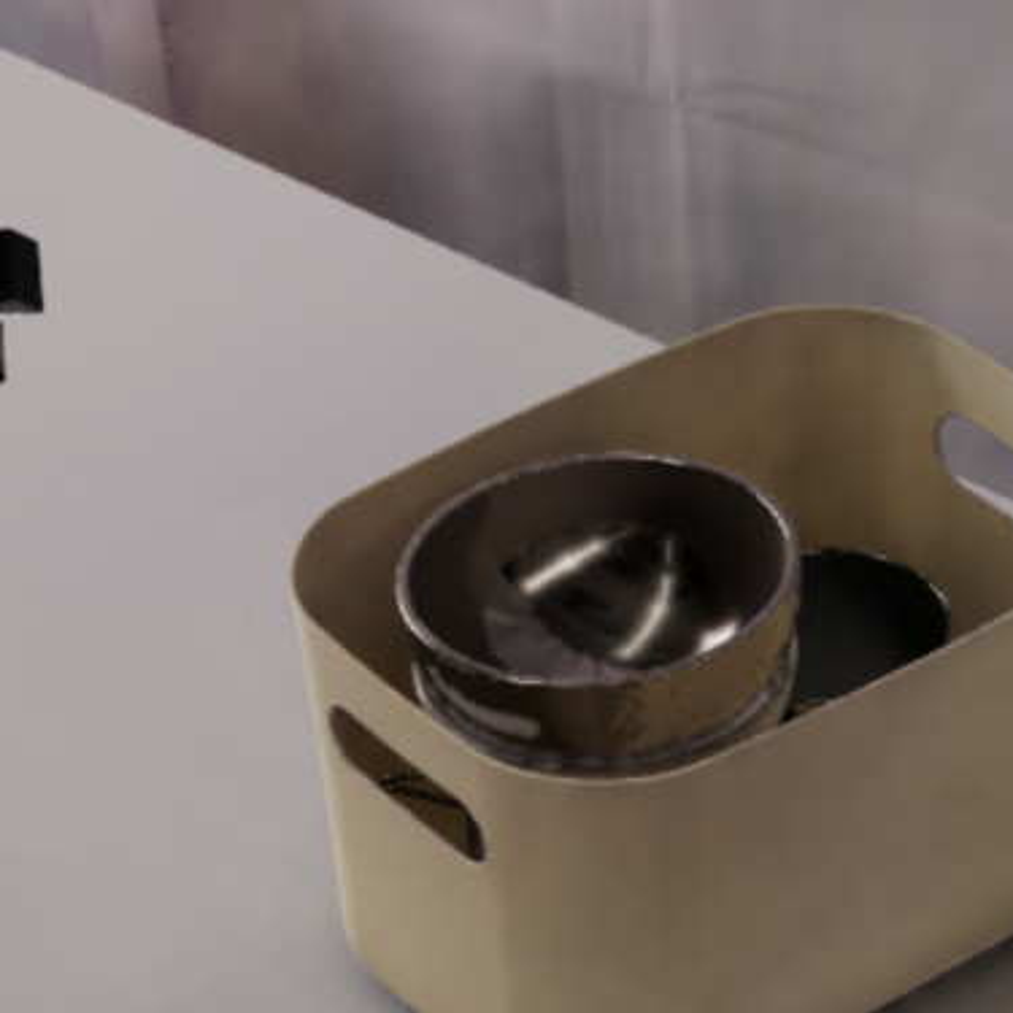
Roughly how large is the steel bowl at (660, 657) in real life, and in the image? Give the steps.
Actual span: about 11.8 cm
Opposite edges: (402, 627), (802, 591)
Span in pixels = sqrt((802 - 402)^2 + (627 - 591)^2) = 402 px
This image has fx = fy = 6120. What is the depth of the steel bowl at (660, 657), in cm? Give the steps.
Distance = focal length * actual span / span in pixels = 6120 * 11.8 / 402 = 179.6 cm
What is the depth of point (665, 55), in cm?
220.7
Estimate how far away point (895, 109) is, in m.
2.15
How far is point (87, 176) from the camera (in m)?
2.27
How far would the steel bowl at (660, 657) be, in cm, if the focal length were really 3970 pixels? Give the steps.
Distance = focal length * actual span / span in pixels = 3970 * 11.8 / 402 = 116.5 cm
